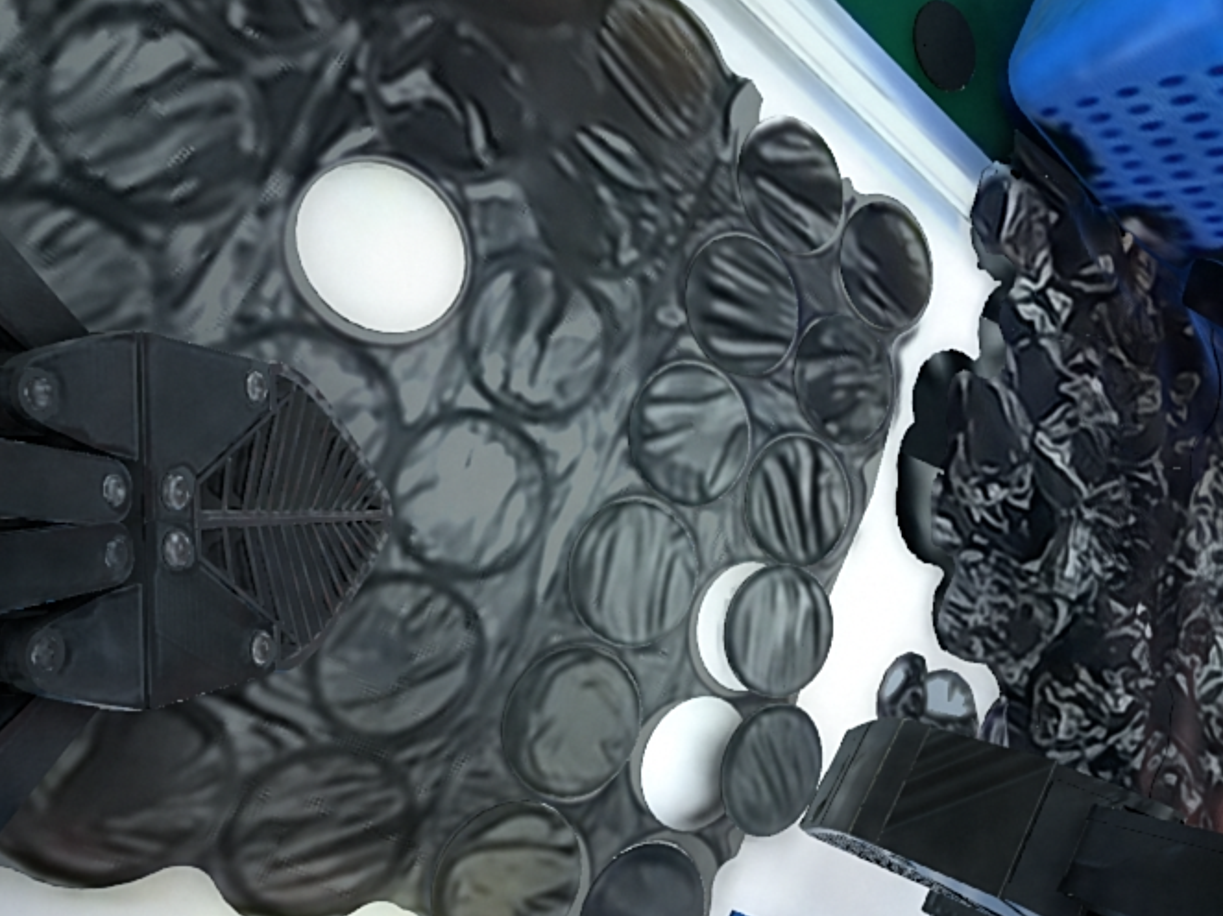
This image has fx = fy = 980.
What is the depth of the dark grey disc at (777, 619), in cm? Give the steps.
Physical span ≈ 3.9 cm
Edges: (777, 563), (777, 697)
Span in pixels = 697 − 563 = 134 px
Depth = focal length × physical span ÷ span in pixels = 980 × 3.9 ÷ 134 = 28.5 cm
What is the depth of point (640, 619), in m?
0.262
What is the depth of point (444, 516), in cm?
23.1
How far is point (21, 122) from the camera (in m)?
0.184
